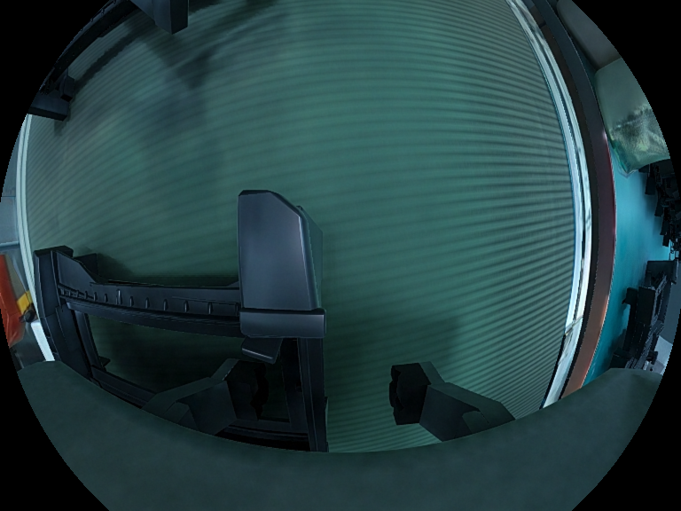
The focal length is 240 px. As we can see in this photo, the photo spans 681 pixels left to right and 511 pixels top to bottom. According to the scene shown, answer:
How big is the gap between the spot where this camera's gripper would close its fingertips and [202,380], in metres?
0.046

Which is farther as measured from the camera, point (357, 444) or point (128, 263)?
point (357, 444)

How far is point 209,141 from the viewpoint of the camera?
0.097 m

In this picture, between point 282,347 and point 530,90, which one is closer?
point 282,347

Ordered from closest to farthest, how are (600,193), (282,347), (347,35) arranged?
(282,347) → (347,35) → (600,193)

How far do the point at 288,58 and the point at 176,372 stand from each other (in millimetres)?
198

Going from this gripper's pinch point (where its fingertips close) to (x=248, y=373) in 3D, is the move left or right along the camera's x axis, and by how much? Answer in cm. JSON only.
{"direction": "left", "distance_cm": 2.6}

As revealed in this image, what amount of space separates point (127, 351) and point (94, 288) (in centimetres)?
8.4

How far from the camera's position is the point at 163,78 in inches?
3.33

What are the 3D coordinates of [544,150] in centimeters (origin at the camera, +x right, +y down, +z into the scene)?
(14.9, -7.6, 11.5)

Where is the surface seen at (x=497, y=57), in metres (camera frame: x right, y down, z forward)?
(0.113, -0.143, 0.101)

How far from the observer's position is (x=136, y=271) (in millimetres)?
103

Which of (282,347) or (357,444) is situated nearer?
(282,347)

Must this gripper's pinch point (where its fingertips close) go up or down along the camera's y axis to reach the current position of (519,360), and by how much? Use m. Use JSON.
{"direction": "down", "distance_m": 0.038}

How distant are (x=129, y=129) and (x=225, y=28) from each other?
8.3cm

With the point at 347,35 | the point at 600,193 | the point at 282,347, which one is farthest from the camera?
the point at 600,193

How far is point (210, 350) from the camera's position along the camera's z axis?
0.116 m

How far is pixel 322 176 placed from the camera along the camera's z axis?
10.6cm

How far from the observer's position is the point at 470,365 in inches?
5.29

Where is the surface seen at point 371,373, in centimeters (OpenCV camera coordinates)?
(1.8, 6.9, 12.7)

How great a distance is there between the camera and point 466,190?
114 mm

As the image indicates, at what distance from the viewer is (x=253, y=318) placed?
4.4cm

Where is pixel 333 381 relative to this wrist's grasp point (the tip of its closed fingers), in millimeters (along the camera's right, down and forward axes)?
(1, 26, 42)

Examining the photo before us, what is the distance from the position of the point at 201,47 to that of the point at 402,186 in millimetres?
146

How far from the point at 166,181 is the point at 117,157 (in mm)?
49

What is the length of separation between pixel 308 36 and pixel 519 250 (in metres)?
0.181

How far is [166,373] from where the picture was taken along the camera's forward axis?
0.380ft
